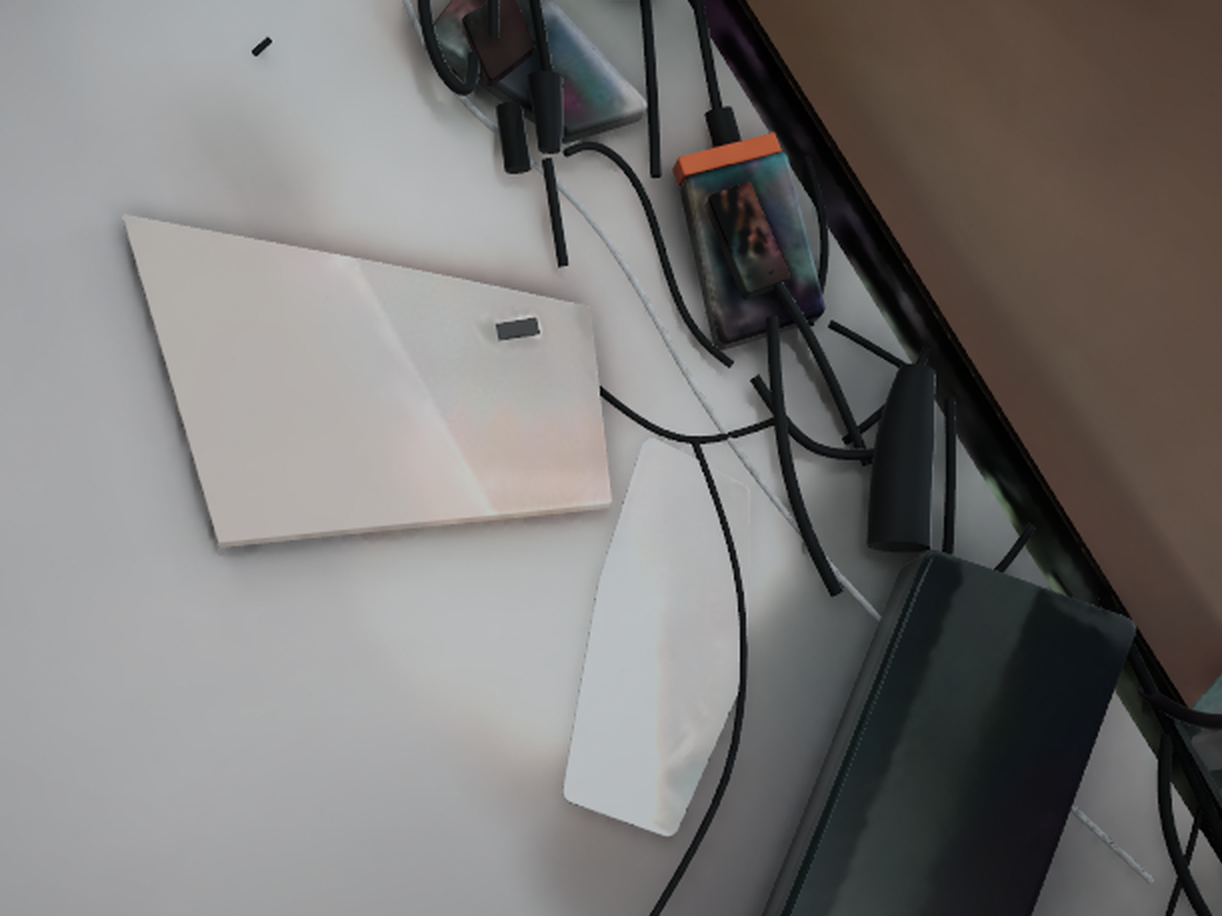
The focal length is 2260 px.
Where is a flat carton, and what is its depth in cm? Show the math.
Pixel: (311, 387)
Edge pixels: (170, 381), (593, 338)
Size in the image = √((593 − 170)² + (381 − 338)²) = 425 px
Actual size ≈ 18.4 cm
Distance = focal length × actual size / size in the image = 2260 × 18.4 / 425 = 97.8 cm
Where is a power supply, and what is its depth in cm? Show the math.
Pixel: (979, 741)
Edge pixels: (835, 734), (1065, 820)
Size in the image = √((1065 − 835)² + (820 − 734)²) = 246 px
Actual size ≈ 10.0 cm
Distance = focal length × actual size / size in the image = 2260 × 10.0 / 246 = 91.9 cm
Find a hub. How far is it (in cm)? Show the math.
Pixel: (725, 237)
Edge pixels: (694, 254), (805, 227)
Size in the image = √((805 − 694)² + (254 − 227)²) = 114 px
Actual size ≈ 5.1 cm
Distance = focal length × actual size / size in the image = 2260 × 5.1 / 114 = 101.1 cm
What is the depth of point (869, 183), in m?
1.01
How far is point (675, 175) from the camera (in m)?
1.02
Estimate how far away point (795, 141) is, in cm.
103.6
